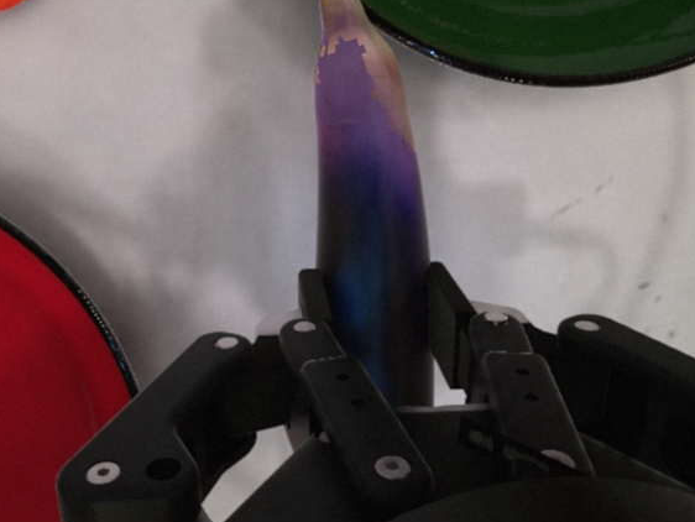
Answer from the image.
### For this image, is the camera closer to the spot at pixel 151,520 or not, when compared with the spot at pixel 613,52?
Yes

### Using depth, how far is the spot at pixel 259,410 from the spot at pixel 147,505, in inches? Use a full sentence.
The actual distance between the spot at pixel 259,410 and the spot at pixel 147,505 is close to 2.0 inches.

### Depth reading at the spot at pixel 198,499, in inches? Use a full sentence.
From the viewpoint of this photo, the spot at pixel 198,499 is 4.6 inches away.

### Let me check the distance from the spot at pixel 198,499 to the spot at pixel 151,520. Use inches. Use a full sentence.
In the real scene, the spot at pixel 198,499 and the spot at pixel 151,520 are separated by 0.3 inches, point to point.

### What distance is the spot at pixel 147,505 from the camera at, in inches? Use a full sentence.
The z-distance from the camera to the spot at pixel 147,505 is 4.4 inches.

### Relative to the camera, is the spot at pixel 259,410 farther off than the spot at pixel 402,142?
No

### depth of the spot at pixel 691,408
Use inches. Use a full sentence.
The z-distance from the camera to the spot at pixel 691,408 is 5.7 inches.

